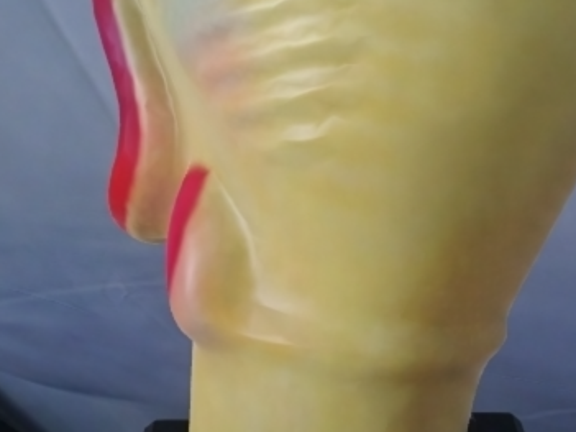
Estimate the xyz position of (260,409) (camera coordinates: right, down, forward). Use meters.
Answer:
(-0.002, 0.017, 0.100)

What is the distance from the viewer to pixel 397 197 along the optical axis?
90mm

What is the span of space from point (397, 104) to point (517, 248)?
0.062ft

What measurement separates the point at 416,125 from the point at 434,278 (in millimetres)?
14

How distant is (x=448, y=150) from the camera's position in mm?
88

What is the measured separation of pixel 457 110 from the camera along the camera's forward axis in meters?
0.087

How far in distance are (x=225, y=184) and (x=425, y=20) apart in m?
0.026

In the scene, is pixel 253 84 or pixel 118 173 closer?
pixel 253 84

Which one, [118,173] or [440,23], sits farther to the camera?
[118,173]

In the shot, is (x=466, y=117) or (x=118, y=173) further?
(x=118, y=173)

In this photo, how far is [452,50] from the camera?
3.36 inches

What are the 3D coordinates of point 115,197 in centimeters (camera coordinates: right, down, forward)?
(-1.7, -0.2, 11.5)

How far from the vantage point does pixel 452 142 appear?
3.47 inches

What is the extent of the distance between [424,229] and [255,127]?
1.6cm

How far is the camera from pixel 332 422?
0.098m

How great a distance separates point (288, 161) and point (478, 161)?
15mm

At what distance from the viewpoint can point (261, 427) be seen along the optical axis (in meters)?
0.100

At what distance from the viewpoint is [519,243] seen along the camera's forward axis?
9.7 cm

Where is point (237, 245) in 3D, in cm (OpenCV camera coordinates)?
(-0.4, 0.3, 10.0)

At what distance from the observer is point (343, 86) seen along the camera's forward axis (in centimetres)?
8.8

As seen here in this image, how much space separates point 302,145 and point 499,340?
0.088ft
